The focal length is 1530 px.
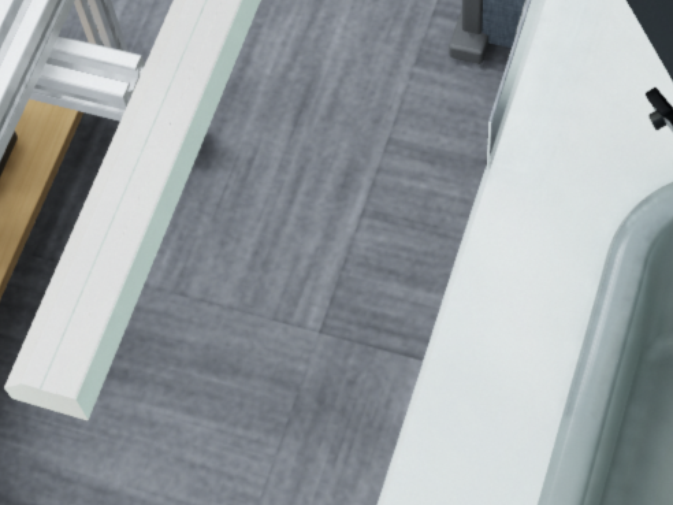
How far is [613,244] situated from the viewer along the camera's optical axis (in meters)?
0.51

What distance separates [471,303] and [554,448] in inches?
2.29

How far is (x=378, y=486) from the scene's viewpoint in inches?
45.33

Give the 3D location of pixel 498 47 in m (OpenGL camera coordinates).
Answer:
(0.138, 0.175, -1.324)

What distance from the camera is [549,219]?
0.52 m

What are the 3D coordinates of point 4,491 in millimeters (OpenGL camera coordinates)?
(-256, -184, -1170)

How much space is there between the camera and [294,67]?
1329 millimetres

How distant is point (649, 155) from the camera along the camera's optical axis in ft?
1.75

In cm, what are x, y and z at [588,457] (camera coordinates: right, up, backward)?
(7.9, -6.4, -47.8)

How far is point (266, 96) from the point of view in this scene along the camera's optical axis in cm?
131.8

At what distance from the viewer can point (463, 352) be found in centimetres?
50.3

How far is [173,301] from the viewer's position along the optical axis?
4.051 feet

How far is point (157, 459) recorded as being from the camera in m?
1.17
